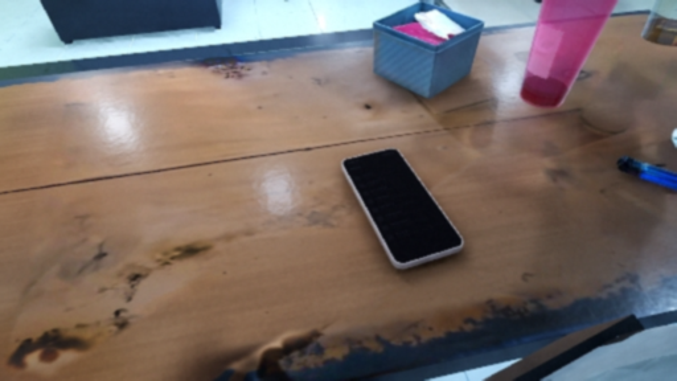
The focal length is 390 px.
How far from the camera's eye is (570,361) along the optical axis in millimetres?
131

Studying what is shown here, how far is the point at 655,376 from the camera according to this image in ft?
0.278

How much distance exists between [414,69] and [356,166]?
0.203 m

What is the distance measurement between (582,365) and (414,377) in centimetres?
23.1

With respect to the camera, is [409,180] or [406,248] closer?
[406,248]

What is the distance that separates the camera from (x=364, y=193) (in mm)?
432

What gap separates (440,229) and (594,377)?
0.298 meters

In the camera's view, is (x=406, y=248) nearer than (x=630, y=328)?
No

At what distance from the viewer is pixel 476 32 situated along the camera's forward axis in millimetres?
573

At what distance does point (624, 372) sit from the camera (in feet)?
0.309

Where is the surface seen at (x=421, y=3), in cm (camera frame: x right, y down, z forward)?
(13.4, -30.3, 63.8)

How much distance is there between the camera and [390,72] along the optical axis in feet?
2.009

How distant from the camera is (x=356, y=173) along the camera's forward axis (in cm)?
45.6

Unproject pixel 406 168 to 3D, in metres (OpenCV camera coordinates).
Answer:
(0.080, -0.026, 0.460)

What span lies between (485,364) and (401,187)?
0.192 m

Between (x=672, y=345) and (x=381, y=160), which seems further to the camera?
(x=381, y=160)

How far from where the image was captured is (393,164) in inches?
18.34
